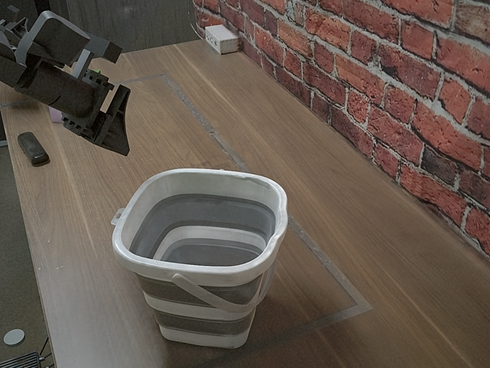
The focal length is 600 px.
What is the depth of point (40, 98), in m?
0.860
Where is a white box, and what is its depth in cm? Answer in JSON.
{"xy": [225, 38], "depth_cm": 186.4}
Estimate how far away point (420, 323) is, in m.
0.950
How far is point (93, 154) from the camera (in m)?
1.401
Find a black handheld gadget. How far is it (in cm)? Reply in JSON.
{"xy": [33, 146], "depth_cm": 139.5}
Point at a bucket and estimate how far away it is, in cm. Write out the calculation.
Pixel: (214, 224)
Endpoints: (178, 341), (208, 169)
Size in pixels = √((208 − 178)² + (341 − 169)²) = 175 px
True size ≈ 27.2 cm
Depth = focal length × true size / size in pixels = 600 × 27.2 / 175 = 93.3 cm
